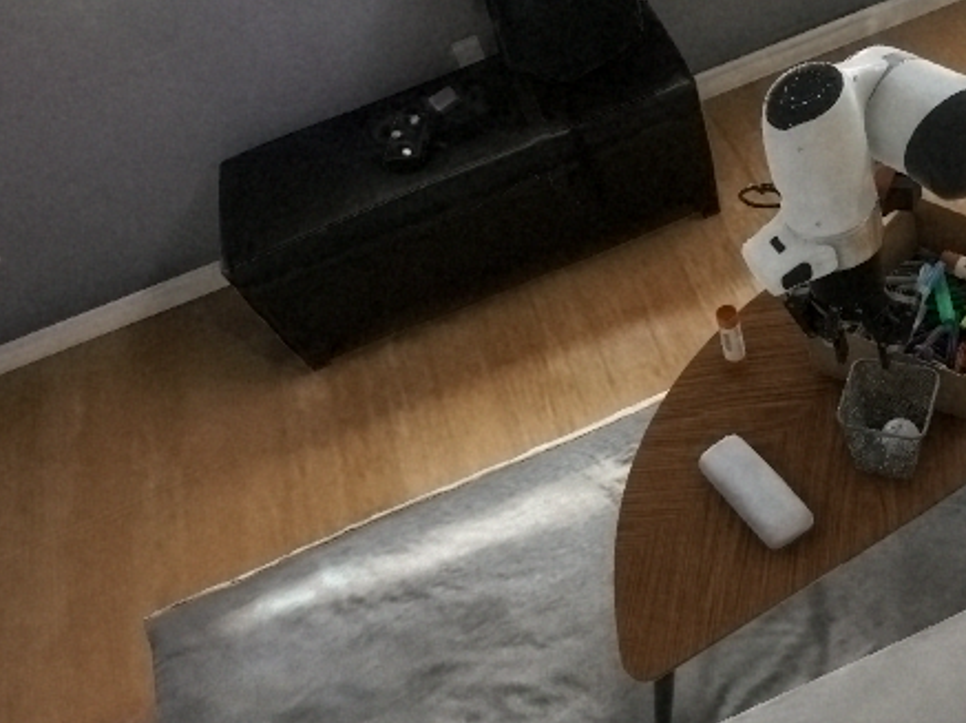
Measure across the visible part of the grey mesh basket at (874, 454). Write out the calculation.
True span ≈ 13.6 cm
Opposite edges: (869, 473), (897, 362)
Span in pixels = √((897 - 869)² + (473 - 362)²) = 114 px
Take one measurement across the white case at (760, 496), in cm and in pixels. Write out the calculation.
True span ≈ 15.3 cm
Opposite edges: (714, 444), (798, 539)
Span in pixels = √((798 - 714)² + (539 - 444)²) = 127 px
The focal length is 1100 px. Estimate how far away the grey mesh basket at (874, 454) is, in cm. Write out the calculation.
Distance from the camera = focal length · true span / span in pixels = 1100 · 13.6 / 114 = 131.2 cm
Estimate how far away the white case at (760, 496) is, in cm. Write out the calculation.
Distance from the camera = focal length · true span / span in pixels = 1100 · 15.3 / 127 = 132.5 cm
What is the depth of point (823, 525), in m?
1.253
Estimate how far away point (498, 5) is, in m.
2.615
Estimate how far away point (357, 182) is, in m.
2.652
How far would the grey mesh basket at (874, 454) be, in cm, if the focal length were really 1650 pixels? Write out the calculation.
Distance from the camera = focal length · true span / span in pixels = 1650 · 13.6 / 114 = 196.8 cm
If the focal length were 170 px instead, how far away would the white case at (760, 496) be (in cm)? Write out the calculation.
Distance from the camera = focal length · true span / span in pixels = 170 · 15.3 / 127 = 20.5 cm
